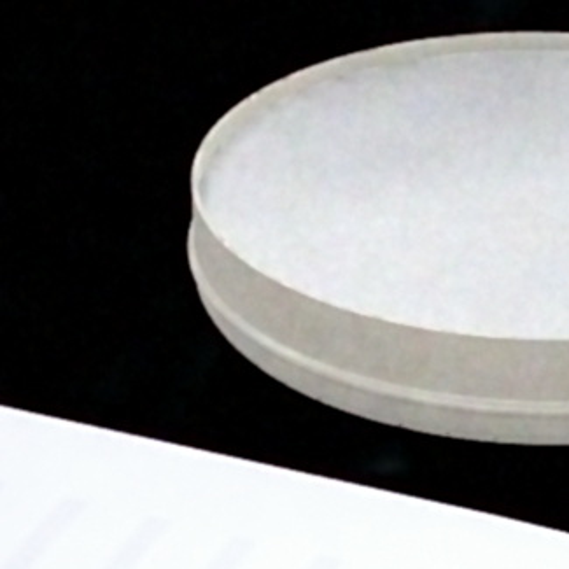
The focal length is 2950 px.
What's the distance to the spot at pixel (55, 39) from the camera position?
Options: 0.188 meters | 0.043 meters | 0.090 meters | 0.392 meters
=> 0.392 meters
So which is further, the spot at pixel (207, 209) or the spot at pixel (324, 42)?
Options: the spot at pixel (207, 209) | the spot at pixel (324, 42)
=> the spot at pixel (324, 42)
Give the depth of the spot at pixel (382, 242) relative to the camera.
Options: 0.962 meters | 0.549 meters | 1.688 meters | 0.313 meters
=> 0.313 meters
camera to the spot at pixel (28, 529) distance pls
Options: 0.253 meters | 0.145 meters | 0.083 meters | 0.048 meters
=> 0.253 meters
Can you tell how far the spot at pixel (55, 407) is from the camera?
Options: 0.307 meters | 0.217 meters
=> 0.307 meters
Estimate the distance from the camera to the spot at pixel (21, 310).
Options: 0.562 meters | 0.325 meters
=> 0.325 meters
What is the distance between the spot at pixel (207, 209) and the spot at pixel (324, 42), measured point to point?
Options: 0.451 meters | 0.074 meters | 0.135 meters | 0.247 meters
=> 0.074 meters
